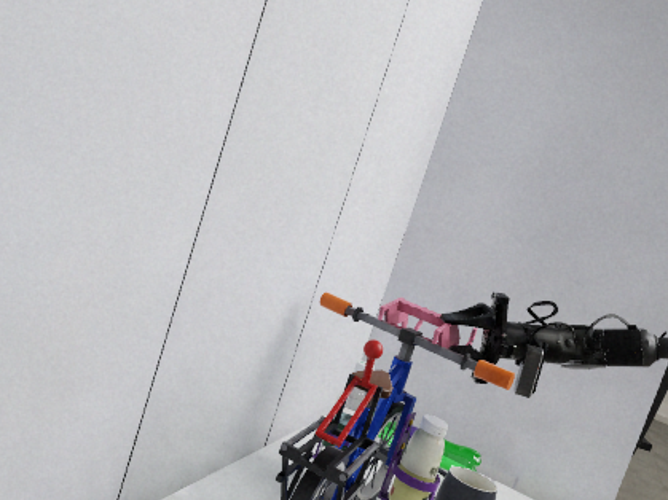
If I'm looking through this camera, how far away is the dark gray mug at <461, 497>?
It's 107.9 cm away.

what depth is the white capped bottle at <420, 464> at
I'd estimate 99.5 cm.

please estimate depth for the cradle at <451, 333>
101.3 cm, roughly.

Pixel <654, 89>: less than 77 cm from camera? Answer yes or no.
No

